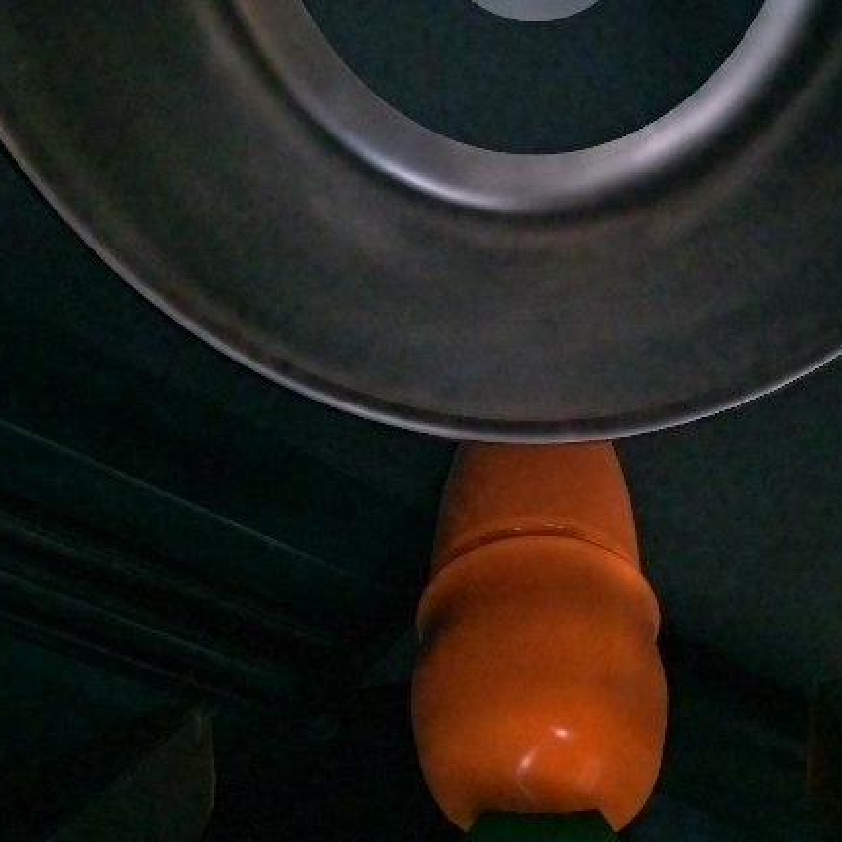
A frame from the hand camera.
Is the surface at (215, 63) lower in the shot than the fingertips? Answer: No.
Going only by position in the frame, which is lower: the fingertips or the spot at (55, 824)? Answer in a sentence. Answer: In the frame, the spot at (55, 824) appears lower than the fingertips.
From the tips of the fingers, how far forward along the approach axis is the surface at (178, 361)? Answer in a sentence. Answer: In the gripper's forward direction, the gap from the tips to the surface at (178, 361) measures 0.079 m.
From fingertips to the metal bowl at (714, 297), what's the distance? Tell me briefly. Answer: Distance from the fingertips to the metal bowl: 0.064 m.
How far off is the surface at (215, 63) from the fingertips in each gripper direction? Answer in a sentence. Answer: To touch the surface at (215, 63), the robot must shift its gripper 0.041 m left, 0.063 m up and 0.057 m forward.
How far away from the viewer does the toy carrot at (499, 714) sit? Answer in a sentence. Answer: The toy carrot at (499, 714) is at a depth of 0.110 m.
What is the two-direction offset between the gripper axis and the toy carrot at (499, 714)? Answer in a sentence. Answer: To line the gripper up with the toy carrot at (499, 714) in its own frame, it should move 0.002 m left and 0.012 m down.
